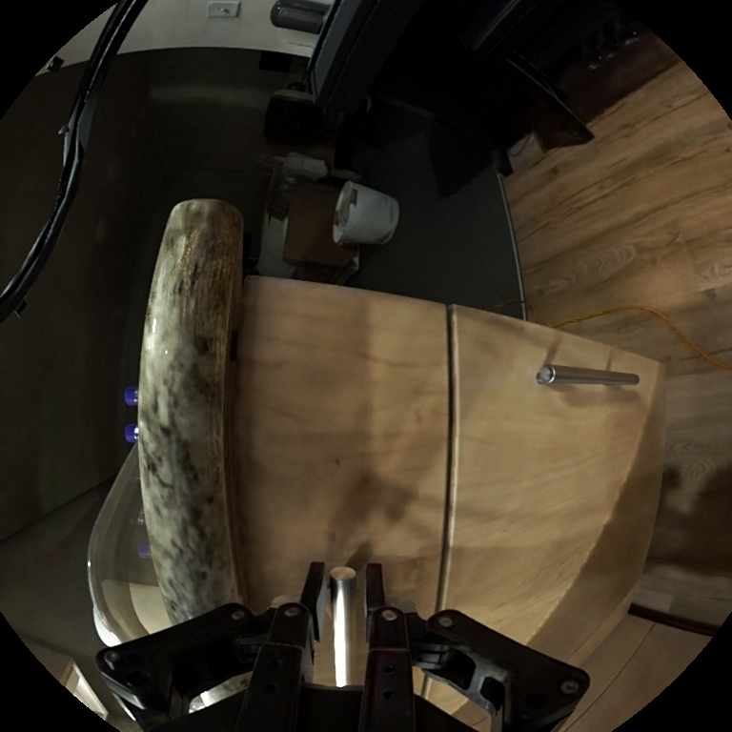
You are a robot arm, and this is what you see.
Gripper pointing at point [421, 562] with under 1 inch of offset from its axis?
Nope
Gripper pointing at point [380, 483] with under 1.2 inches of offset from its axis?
Nope
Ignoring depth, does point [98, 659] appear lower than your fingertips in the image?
Yep
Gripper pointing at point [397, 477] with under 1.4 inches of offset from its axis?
Nope
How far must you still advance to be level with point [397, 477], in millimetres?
30 millimetres
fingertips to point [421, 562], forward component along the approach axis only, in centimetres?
3.6 centimetres
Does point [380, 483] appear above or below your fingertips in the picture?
Above
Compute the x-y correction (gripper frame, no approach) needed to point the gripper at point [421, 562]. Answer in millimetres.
43 millimetres right, 14 millimetres down
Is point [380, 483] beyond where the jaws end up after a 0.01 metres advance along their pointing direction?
Yep
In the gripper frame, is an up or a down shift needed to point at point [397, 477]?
Up
